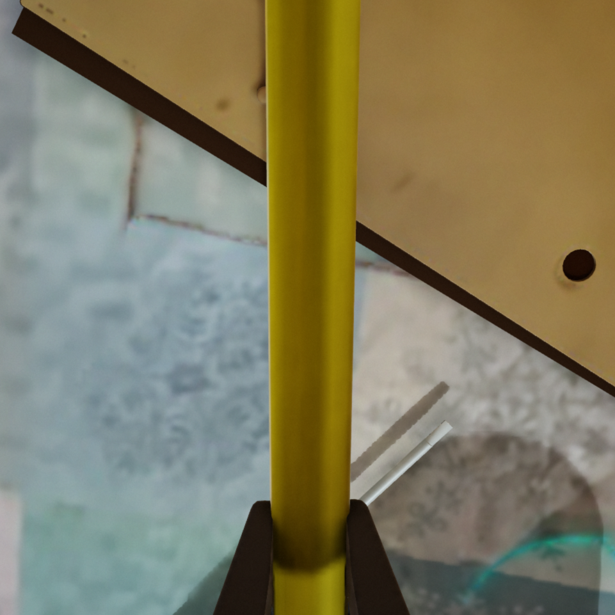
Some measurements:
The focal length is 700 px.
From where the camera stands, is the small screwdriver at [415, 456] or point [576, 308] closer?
point [576, 308]
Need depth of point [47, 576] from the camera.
229 millimetres
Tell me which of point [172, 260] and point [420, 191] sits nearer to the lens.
point [420, 191]
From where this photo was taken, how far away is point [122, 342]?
207 millimetres
